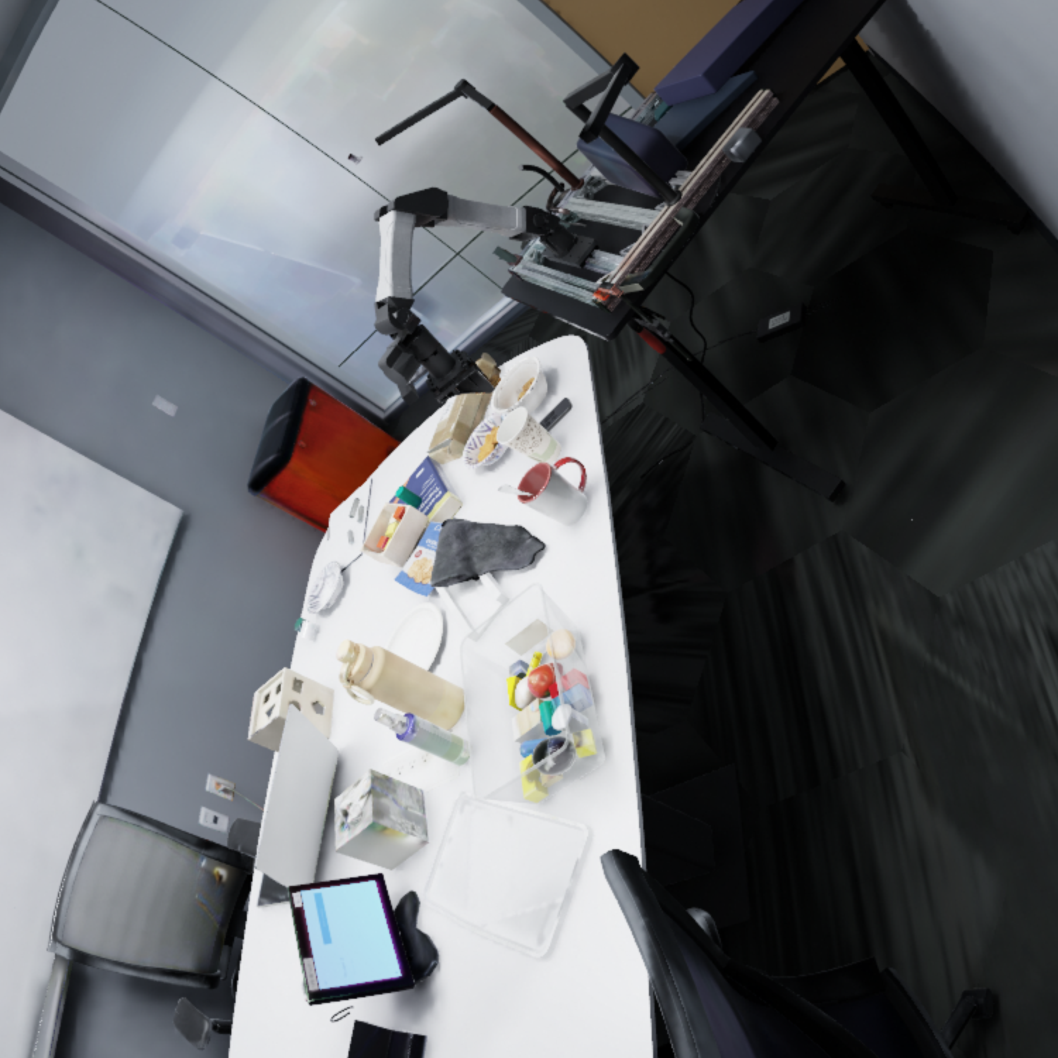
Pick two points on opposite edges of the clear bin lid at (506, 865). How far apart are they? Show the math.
Physical size ~ 21.4 cm
Opposite edges: (482, 935), (527, 808)
Size in pixels = sqrt((527 - 482)**2 + (935 - 808)**2) = 135 px
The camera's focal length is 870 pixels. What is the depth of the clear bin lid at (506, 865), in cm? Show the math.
Depth = focal length * physical size / size in pixels = 870 * 21.4 / 135 = 137.9 cm
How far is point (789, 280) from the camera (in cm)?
265.7
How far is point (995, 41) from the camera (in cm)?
107.4
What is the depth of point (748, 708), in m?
2.100
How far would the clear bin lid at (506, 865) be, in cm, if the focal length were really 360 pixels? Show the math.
Depth = focal length * physical size / size in pixels = 360 * 21.4 / 135 = 57.1 cm
